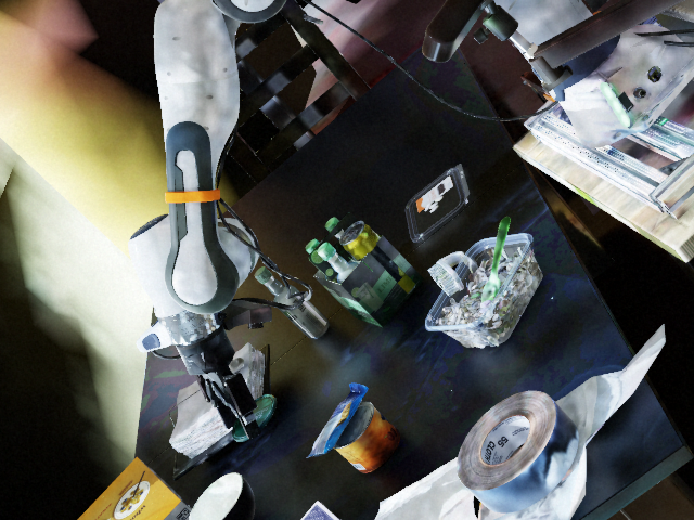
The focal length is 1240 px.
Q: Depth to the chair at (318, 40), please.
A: Roughly 3.29 m
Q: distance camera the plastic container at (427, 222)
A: Roughly 2.25 m
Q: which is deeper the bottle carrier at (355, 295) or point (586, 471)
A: The bottle carrier at (355, 295)
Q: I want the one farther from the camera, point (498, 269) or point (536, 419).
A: Point (498, 269)
